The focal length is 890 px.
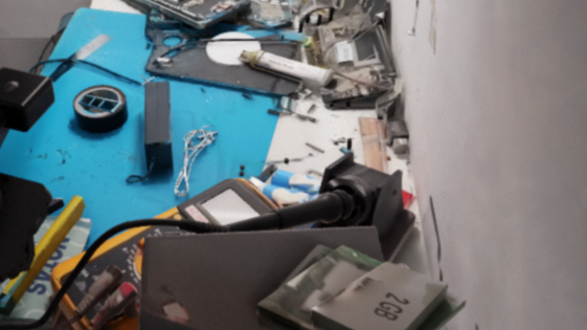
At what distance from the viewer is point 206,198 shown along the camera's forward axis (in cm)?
73.2

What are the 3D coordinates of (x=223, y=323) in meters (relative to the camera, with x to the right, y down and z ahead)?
(-0.041, 0.092, 0.520)

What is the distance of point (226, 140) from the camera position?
2.758ft

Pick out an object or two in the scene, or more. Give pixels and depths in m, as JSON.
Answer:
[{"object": "white round sticker", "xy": [232, 50], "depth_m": 0.933}, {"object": "white tube", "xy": [257, 58], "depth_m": 0.907}, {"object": "dark phone back cover", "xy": [200, 64], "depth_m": 0.920}, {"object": "circuit board", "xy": [339, 313], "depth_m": 0.506}]

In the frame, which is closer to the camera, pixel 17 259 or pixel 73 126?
pixel 17 259

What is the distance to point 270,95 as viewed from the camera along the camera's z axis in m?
0.893

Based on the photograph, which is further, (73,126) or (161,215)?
(73,126)

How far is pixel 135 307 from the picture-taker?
2.115ft

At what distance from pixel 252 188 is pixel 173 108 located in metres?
0.171

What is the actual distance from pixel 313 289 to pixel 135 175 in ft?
1.030

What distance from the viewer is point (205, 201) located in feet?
2.398

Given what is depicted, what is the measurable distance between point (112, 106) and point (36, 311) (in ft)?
0.870

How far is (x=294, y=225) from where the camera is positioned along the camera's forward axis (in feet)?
2.119

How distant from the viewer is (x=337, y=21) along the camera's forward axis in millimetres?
973

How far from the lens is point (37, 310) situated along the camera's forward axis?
0.671 m

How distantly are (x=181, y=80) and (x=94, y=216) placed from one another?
0.673 feet

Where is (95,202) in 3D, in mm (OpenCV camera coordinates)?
(-173, 33, 775)

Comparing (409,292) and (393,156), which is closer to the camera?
(409,292)
